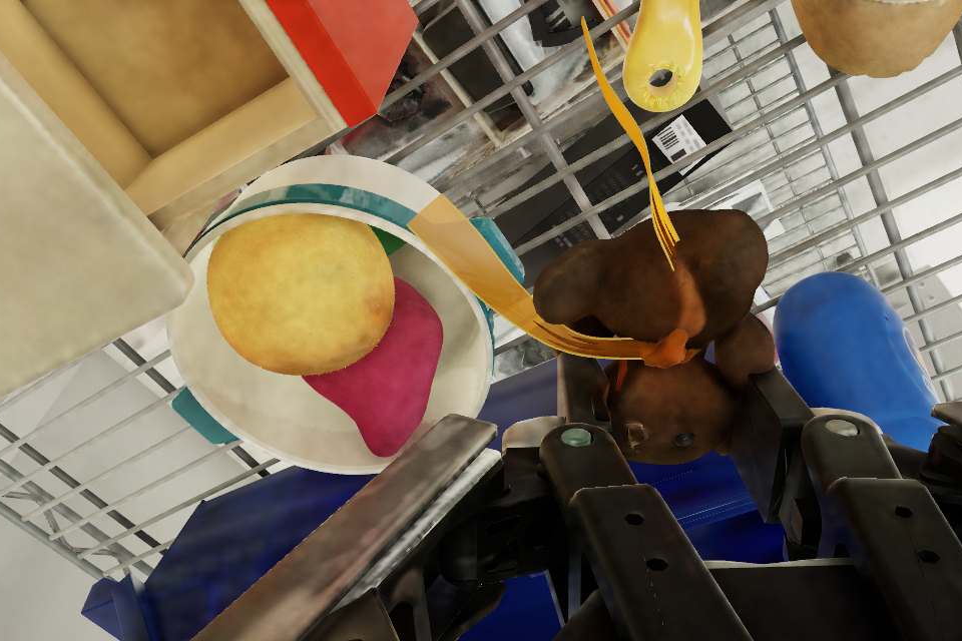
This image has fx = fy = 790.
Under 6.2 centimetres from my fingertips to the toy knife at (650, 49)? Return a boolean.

false

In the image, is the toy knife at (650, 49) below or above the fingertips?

above

